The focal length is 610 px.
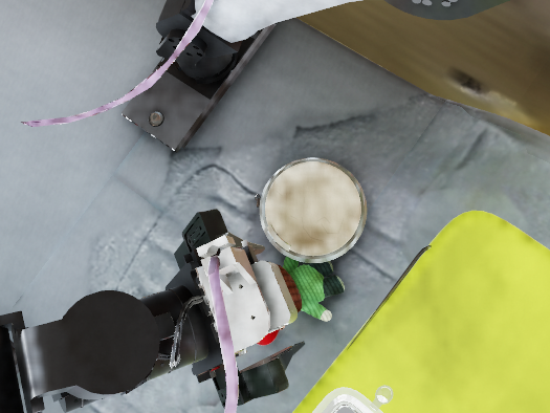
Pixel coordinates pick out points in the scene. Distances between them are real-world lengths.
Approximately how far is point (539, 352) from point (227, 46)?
0.334 m

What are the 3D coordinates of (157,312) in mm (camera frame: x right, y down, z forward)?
(-82, 74, 421)

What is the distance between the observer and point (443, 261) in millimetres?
457

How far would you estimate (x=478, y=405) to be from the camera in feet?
1.405

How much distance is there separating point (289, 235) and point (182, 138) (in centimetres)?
15.2

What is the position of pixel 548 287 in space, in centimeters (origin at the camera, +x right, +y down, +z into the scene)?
(19.1, 5.7, 43.9)

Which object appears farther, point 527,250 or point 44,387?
point 527,250

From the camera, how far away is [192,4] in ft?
1.566

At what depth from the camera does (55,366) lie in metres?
0.316

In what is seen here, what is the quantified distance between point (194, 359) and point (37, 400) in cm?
11.7

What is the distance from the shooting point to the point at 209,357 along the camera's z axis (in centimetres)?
44.1

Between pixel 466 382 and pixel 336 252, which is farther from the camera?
pixel 336 252

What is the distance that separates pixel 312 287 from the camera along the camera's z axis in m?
0.573

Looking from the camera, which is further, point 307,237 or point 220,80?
point 220,80

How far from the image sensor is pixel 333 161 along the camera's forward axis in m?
0.605

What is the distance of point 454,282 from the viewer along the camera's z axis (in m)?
0.452

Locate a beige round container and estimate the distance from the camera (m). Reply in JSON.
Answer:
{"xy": [316, 201], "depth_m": 0.581}

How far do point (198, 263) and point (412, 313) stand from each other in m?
0.160
